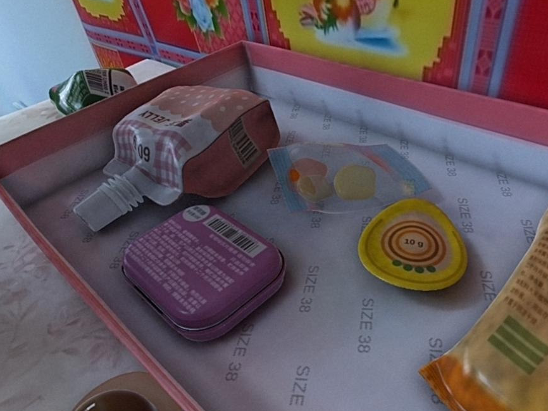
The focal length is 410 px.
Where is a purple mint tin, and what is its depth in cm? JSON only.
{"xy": [195, 297], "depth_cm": 13.9}
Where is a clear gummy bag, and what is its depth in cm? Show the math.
Pixel: (339, 173)
Edge pixels: (276, 177), (425, 177)
Span in pixels = 425 - 276 = 149 px
True span ≈ 6.7 cm
Depth = focal length · true span / span in pixels = 410 · 6.7 / 149 = 18.4 cm
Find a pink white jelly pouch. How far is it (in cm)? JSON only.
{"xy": [182, 125], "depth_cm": 18.6}
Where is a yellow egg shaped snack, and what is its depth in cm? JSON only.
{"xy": [402, 233], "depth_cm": 15.2}
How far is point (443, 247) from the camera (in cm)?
14.6
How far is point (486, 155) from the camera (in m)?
0.195
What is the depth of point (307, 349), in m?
0.137
